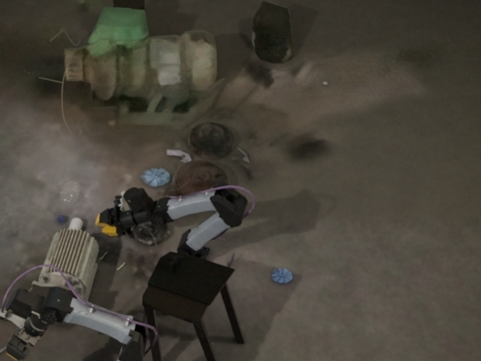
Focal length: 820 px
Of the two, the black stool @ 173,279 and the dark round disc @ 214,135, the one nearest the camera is the black stool.
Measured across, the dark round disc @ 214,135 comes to 0.18 metres.
